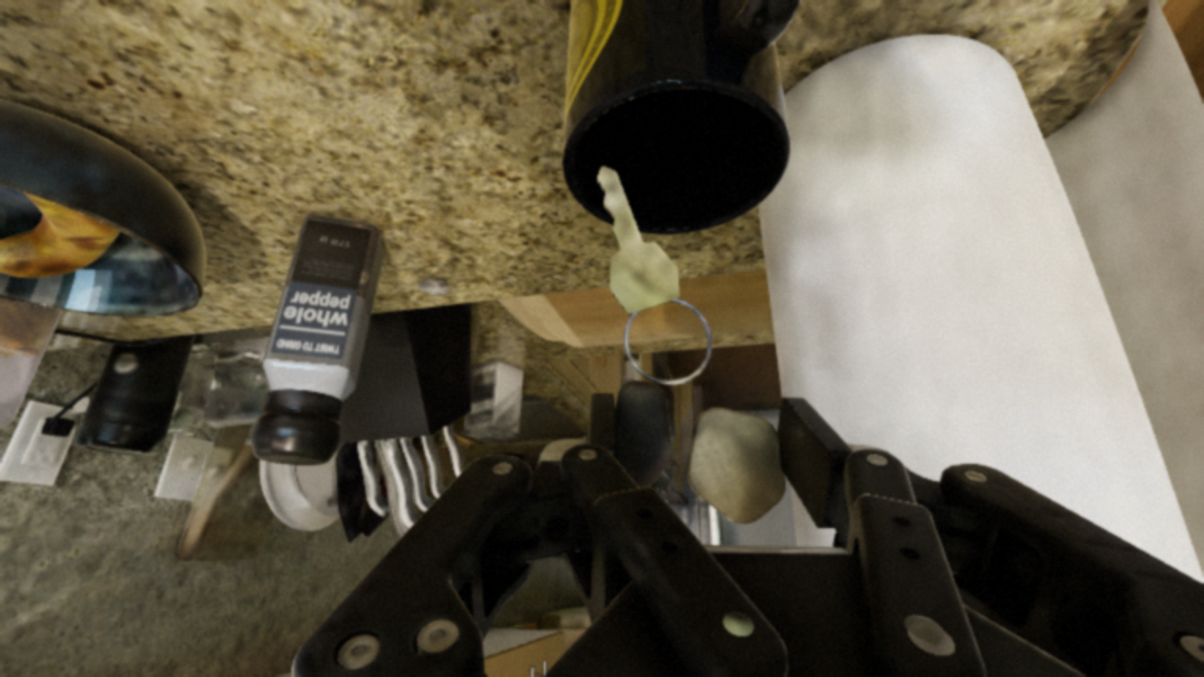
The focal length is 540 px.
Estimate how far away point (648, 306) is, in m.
0.177
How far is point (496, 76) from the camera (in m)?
0.280
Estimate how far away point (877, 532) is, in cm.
9.0
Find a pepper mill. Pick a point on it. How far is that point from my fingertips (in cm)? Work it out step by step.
Where the fingertips would meet: pixel (694, 420), depth ~ 17.0 cm
Pepper mill: pixel (303, 358), depth ~ 35.4 cm
Forward = object depth - fingertip depth = 35.4 - 17.0 = 18.4 cm
Right of the fingertips ~ -22.6 cm
Down from the fingertips ~ -1.3 cm
Straight-line distance = sqrt(forward**2 + right**2 + down**2) = sqrt(18.4**2 + (-22.6)**2 + (-1.3)**2) = 29.2 cm
